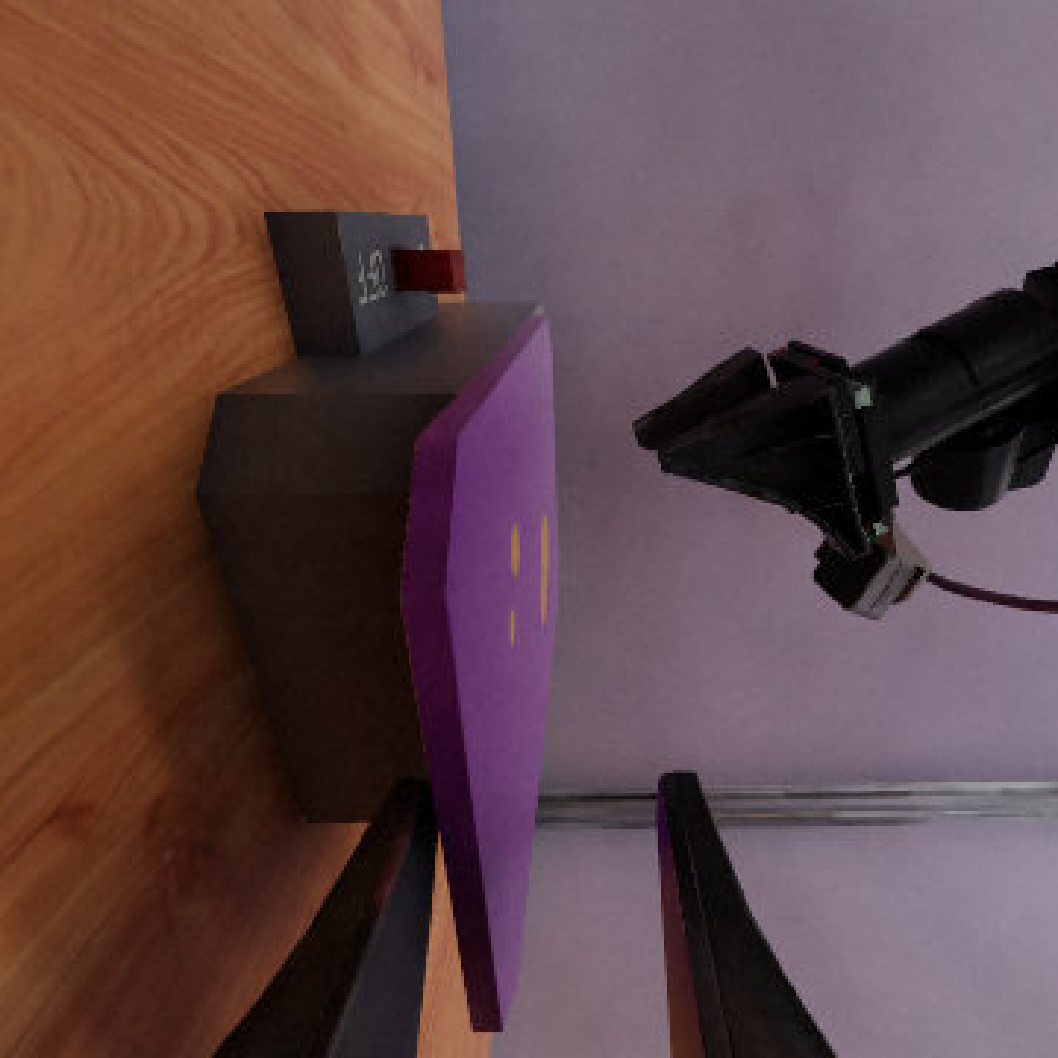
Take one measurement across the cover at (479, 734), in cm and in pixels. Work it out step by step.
Physical size ≈ 12.4 cm
Opposite edges: (479, 370), (479, 1031)
Apparent size = 1031 − 370 = 661 px
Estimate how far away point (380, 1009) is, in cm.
7.9
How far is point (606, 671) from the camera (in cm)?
60.0
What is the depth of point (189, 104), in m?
0.122
